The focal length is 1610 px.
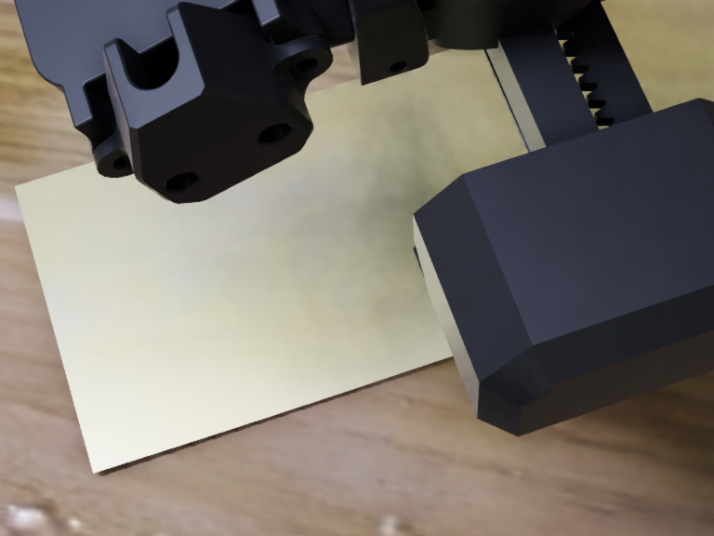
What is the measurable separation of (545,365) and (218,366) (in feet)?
0.467

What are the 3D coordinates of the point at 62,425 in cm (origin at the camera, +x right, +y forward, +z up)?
(-7.1, 38.7, -3.8)

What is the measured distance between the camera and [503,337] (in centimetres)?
26.5

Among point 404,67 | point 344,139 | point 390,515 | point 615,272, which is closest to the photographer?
point 615,272

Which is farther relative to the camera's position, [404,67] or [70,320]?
[70,320]

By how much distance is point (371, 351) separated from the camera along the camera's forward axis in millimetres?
389

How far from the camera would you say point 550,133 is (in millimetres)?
283

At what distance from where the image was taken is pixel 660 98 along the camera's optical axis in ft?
1.359

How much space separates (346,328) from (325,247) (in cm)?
2.2

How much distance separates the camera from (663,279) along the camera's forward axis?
26.4cm

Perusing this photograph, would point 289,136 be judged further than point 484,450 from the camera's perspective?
No

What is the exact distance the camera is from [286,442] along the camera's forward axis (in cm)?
38.3

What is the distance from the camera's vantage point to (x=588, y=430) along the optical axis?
38.1 cm

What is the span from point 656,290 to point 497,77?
0.063 metres

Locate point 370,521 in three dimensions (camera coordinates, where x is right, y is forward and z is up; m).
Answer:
(0.003, 0.374, -0.059)

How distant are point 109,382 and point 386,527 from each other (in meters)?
0.075

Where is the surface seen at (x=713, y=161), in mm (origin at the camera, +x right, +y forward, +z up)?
(60, 273, 18)

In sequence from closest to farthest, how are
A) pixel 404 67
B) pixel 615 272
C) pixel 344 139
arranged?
pixel 615 272 → pixel 404 67 → pixel 344 139

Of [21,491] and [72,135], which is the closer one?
[21,491]

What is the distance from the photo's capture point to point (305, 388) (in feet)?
1.267

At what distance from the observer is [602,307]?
0.862 ft

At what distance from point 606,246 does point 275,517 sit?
0.138 meters

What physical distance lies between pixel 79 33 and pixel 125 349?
0.437 ft
